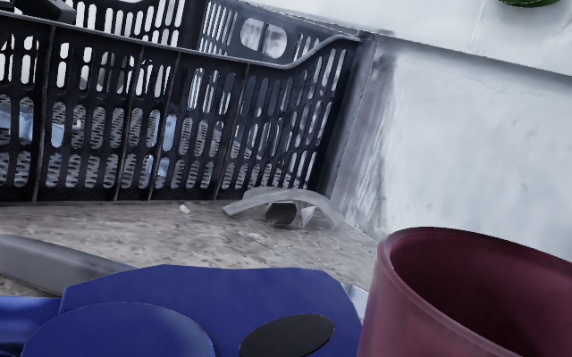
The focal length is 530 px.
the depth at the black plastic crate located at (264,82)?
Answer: 0.700 m.
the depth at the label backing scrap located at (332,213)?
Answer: 0.535 m.
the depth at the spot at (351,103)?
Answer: 0.574 m.
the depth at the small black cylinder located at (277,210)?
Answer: 0.500 m.
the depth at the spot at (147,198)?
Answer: 0.484 m.
